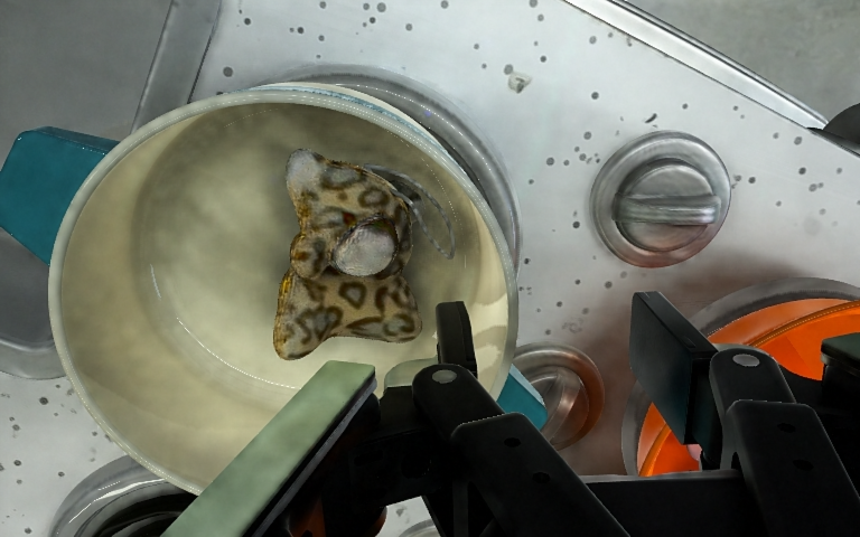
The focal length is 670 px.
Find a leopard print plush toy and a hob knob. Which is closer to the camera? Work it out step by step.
Leopard print plush toy: pixel (373, 294), depth: about 21.7 cm
Hob knob: pixel (676, 197), depth: about 24.5 cm
Comparison: 21.7 < 24.5
Closer: leopard print plush toy
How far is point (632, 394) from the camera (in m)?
0.29
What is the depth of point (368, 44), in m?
0.23
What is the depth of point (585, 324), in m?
0.27
